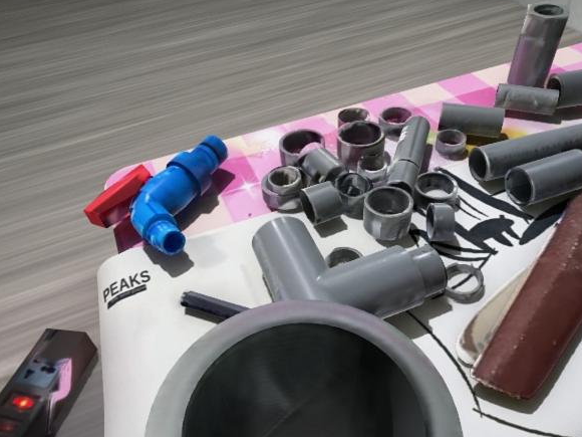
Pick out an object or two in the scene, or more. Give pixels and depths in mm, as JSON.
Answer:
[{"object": "gray pipe ring", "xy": [362, 163], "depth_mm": 335}, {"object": "gray pipe offcut", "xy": [513, 99], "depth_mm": 366}, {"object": "upright pipe fitting", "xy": [537, 49], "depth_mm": 375}, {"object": "black power strip", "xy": [43, 374], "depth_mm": 516}]

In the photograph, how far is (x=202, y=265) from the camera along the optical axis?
282mm

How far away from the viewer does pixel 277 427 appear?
7.9 cm

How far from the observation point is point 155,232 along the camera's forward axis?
0.274 meters

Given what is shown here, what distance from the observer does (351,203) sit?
298 millimetres

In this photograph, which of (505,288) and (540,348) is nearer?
(540,348)

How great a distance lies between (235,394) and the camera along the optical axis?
0.214 feet

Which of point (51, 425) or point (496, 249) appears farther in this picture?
point (51, 425)

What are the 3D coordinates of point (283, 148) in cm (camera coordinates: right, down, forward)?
(-0.5, -5.1, 33.7)

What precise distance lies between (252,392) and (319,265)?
165mm

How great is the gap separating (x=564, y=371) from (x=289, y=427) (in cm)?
19.0

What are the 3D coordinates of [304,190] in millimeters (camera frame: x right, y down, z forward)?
(9, -17, 291)

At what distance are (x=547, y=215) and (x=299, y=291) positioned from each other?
178 mm

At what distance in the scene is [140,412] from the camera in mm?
217

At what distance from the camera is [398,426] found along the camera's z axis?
0.060 m

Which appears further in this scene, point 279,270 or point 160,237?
point 160,237

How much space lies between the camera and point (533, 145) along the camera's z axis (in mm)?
305

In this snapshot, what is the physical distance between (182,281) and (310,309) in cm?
22.4
